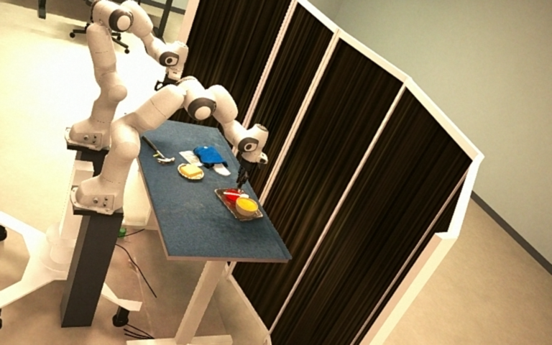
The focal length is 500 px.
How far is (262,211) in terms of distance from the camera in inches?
104.86

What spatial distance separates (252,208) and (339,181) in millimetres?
465

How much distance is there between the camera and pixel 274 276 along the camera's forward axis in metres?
2.848

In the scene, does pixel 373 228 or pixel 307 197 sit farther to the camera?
pixel 307 197

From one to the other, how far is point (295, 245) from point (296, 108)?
0.738m

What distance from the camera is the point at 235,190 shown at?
8.916 feet

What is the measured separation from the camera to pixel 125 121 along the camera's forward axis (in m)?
2.046

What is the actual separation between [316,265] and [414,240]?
79.4 centimetres

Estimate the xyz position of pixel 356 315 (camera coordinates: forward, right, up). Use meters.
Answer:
(2.035, 0.327, -0.580)

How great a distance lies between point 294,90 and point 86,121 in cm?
109.6

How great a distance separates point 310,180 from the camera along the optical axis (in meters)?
2.619

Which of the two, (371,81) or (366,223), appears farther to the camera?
(371,81)

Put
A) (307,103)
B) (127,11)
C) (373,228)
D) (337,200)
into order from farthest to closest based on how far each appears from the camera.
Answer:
(307,103), (337,200), (127,11), (373,228)

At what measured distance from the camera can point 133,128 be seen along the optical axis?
2.052 metres

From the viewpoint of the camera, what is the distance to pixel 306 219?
8.670 feet

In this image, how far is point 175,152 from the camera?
9.281 feet

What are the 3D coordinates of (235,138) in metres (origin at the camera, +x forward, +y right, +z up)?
(2.365, -0.191, 0.160)
